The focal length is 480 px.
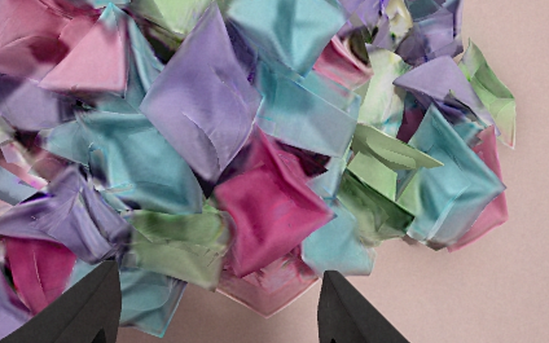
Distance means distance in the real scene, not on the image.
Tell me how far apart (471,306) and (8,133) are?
0.748 feet

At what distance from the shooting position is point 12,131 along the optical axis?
18.5 cm

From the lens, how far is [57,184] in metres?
0.195

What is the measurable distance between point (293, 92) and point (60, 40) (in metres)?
0.093

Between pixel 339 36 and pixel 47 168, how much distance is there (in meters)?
0.147

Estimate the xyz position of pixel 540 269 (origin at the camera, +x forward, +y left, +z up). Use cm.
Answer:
(25.6, -13.2, -5.0)

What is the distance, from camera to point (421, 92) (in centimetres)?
25.1

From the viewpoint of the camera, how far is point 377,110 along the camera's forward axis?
0.817 feet

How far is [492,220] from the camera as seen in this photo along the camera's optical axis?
25.2 centimetres

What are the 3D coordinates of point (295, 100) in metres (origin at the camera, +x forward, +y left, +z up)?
(0.191, -0.007, 0.028)

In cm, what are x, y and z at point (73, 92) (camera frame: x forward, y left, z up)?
(17.5, 7.7, 3.0)

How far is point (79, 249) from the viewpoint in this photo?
0.185m

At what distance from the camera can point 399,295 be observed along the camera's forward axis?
0.243 metres

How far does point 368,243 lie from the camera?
0.795 ft

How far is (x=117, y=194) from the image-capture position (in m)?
0.193

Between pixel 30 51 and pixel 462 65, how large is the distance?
0.709ft
